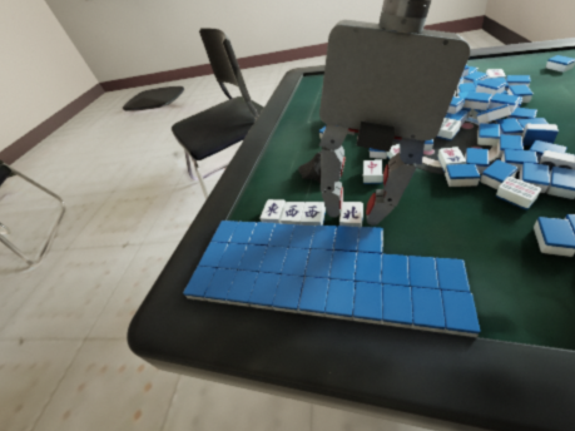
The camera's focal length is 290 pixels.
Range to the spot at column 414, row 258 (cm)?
About 38.9 centimeters from the camera.
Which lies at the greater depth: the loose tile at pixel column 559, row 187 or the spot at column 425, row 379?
That's the loose tile at pixel column 559, row 187.
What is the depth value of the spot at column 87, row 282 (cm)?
Maybe 162.4 centimeters.
